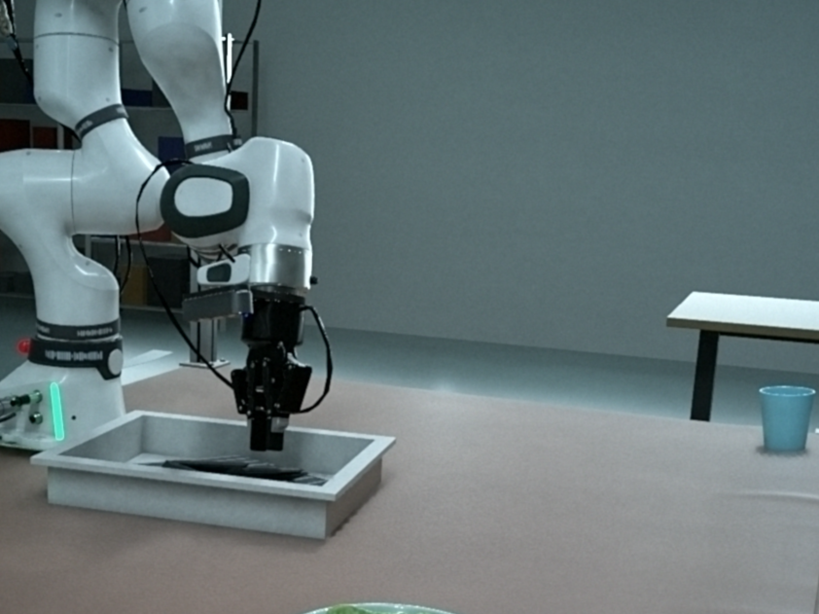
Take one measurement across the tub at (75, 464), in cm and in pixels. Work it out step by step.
Real size ≈ 40.5 cm
Edges: (38, 454), (373, 489)
Apparent size = √((373 - 38)² + (489 - 454)²) = 337 px
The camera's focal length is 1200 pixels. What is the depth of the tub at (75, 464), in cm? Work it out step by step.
Depth = focal length × real size / apparent size = 1200 × 40.5 / 337 = 144.2 cm
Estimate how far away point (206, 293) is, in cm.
136.5
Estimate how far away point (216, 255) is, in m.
1.477
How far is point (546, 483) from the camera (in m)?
1.591
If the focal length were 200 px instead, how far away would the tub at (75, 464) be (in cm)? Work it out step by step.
Depth = focal length × real size / apparent size = 200 × 40.5 / 337 = 24.0 cm
